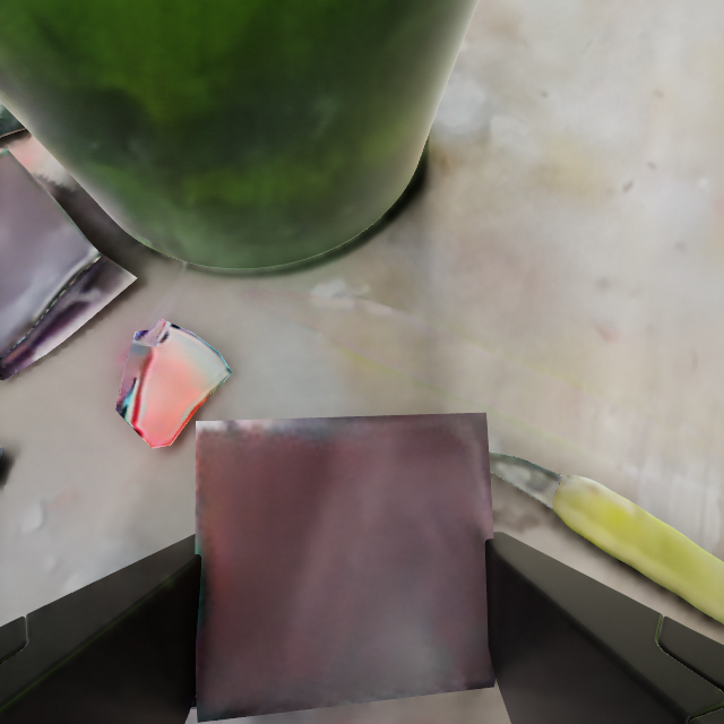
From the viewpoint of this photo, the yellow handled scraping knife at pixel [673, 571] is 133 mm away.
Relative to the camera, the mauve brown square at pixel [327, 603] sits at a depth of 80 mm.
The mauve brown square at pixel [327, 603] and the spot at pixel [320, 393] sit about 80 mm from each other.
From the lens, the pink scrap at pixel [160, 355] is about 155 mm away.
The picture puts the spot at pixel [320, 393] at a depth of 156 mm.
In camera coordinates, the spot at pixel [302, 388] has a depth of 156 mm.
